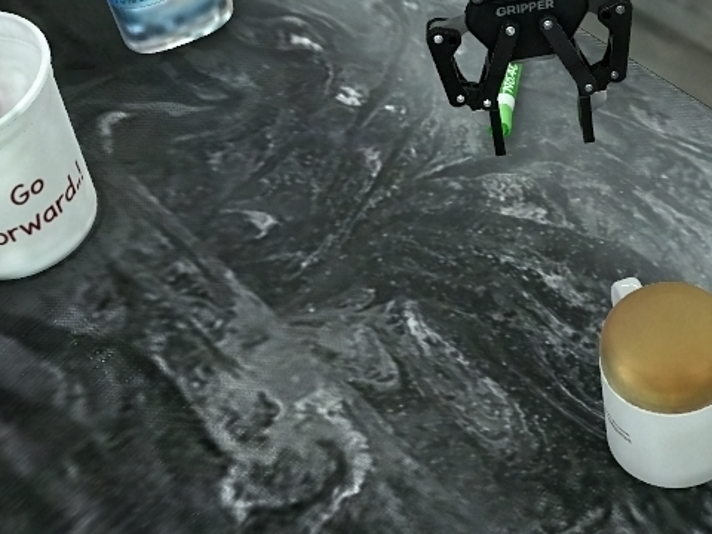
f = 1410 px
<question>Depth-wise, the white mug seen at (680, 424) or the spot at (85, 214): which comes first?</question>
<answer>The white mug seen at (680, 424)</answer>
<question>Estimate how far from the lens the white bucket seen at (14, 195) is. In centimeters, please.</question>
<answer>106.3 cm</answer>
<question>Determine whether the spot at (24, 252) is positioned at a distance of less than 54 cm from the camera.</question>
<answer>No</answer>
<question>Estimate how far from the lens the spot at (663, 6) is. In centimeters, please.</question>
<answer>266.0 cm</answer>
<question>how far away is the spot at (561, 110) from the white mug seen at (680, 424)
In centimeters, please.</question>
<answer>37.0 cm</answer>
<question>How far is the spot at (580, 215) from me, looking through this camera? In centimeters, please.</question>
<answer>106.1 cm</answer>
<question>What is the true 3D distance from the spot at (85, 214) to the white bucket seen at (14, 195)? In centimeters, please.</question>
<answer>8.6 cm</answer>
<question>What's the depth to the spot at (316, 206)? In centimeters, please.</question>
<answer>112.1 cm</answer>
